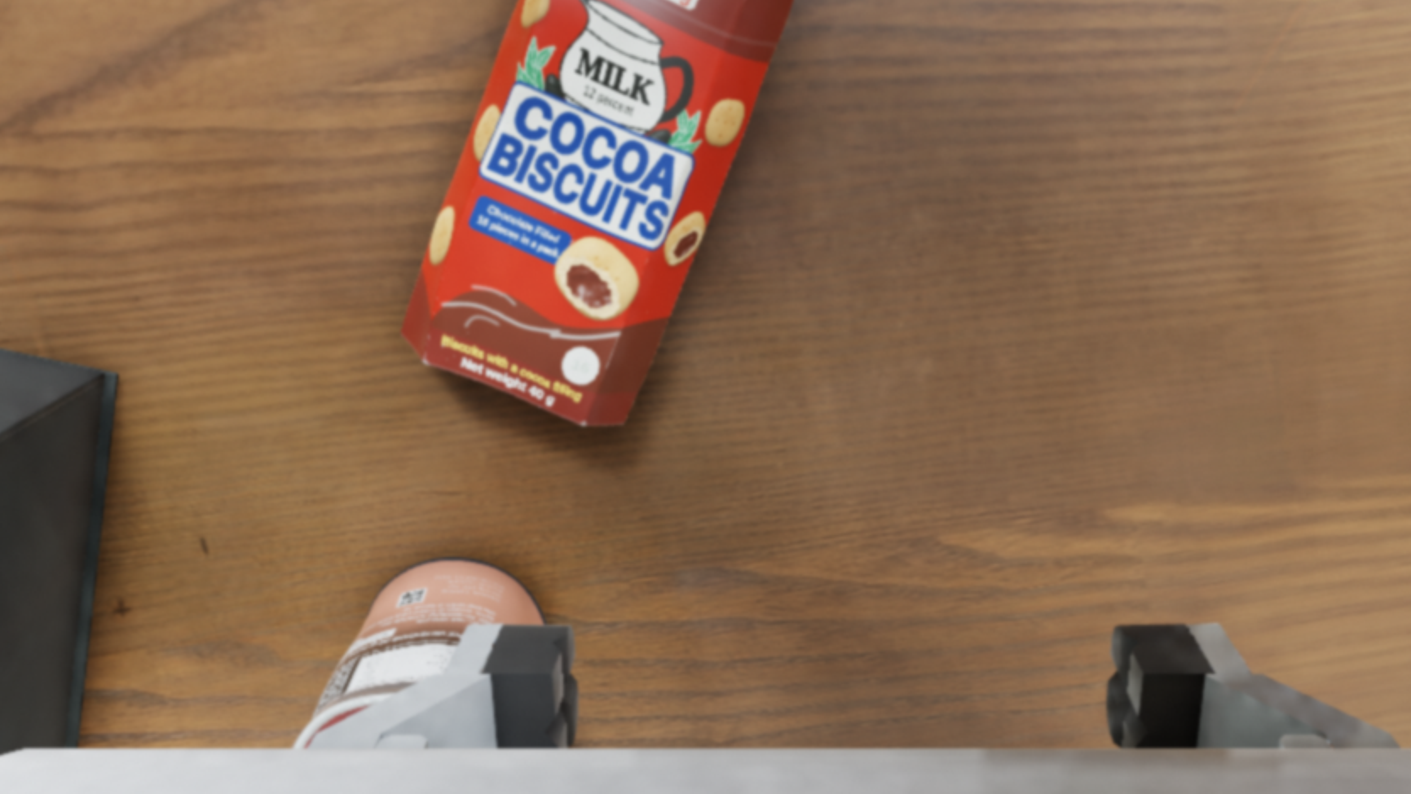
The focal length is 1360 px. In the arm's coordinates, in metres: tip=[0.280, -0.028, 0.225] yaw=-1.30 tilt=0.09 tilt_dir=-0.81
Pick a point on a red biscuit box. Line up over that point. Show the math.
Red biscuit box: pixel (565, 175)
Going straight down, the gripper lands at: (751, 298)
Gap right in the image: about -0.057 m
Gap up in the image: about 0.046 m
Image right, in the arm's axes = (cos(yaw), sin(yaw)) = (cos(-1.30), sin(-1.30)) = (0.267, -0.964)
Image up, in the arm's axes = (-sin(yaw), cos(yaw)) = (0.964, 0.267)
Move = gap right * image right + gap up * image up = -0.057 * (0.267, -0.964) + 0.046 * (0.964, 0.267) = (0.029, 0.067) m
Goal = tip + move = (0.280, -0.028) + (0.029, 0.067) = (0.309, 0.039) m
Distance to move = sqrt(0.029^2 + 0.067^2) = 0.073 m
Already lined up (within 0.02 m)? 0.073 >= 0.02, so no
